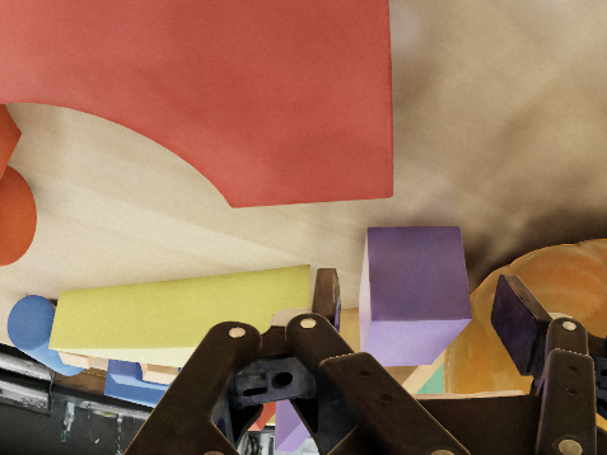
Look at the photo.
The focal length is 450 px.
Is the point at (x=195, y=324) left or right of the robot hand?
left
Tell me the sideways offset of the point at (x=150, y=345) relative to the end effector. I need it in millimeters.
122 mm left
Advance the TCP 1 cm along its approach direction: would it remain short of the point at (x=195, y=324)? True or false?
true
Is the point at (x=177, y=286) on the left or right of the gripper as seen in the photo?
left
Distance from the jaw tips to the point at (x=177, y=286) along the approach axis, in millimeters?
42 mm
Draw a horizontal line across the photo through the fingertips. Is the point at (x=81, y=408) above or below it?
below
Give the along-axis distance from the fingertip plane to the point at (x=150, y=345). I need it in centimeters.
2.0 cm
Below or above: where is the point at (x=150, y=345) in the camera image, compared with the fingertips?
below
